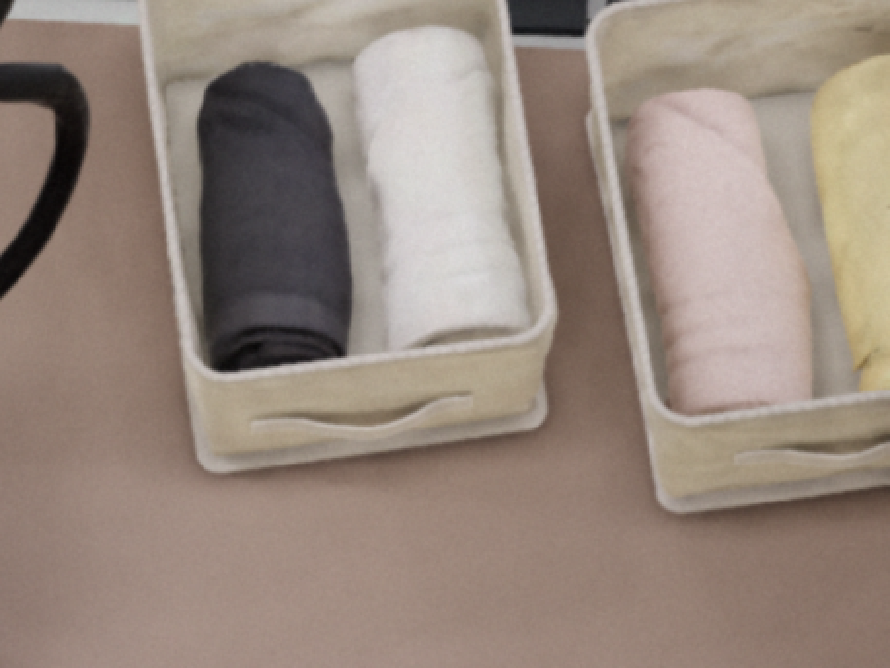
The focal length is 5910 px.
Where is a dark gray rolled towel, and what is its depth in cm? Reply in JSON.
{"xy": [273, 300], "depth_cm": 356.0}
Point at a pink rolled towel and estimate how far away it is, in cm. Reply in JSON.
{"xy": [762, 310], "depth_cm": 354.3}
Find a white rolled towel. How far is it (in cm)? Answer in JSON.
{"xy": [400, 74], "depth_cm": 361.7}
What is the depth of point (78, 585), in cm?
359.0
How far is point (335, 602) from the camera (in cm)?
357.2
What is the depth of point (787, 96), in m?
3.68
